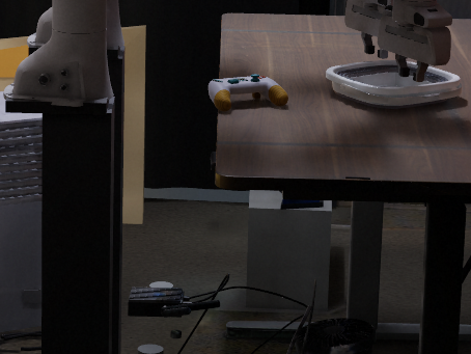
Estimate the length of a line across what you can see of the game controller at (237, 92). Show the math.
Actual size: about 15.4 cm
Opposite edges: (209, 94), (283, 89)
Size in the image = sqrt((283 - 209)^2 + (94 - 89)^2) = 74 px
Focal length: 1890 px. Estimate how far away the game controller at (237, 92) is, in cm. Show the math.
Distance from the camera = focal length * actual size / size in the image = 1890 * 15.4 / 74 = 393.3 cm
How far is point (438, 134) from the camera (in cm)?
368.8
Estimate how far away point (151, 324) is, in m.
5.095
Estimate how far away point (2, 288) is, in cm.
498.0
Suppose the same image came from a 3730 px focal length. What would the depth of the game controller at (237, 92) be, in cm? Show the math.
Distance from the camera = focal length * actual size / size in the image = 3730 * 15.4 / 74 = 776.2 cm
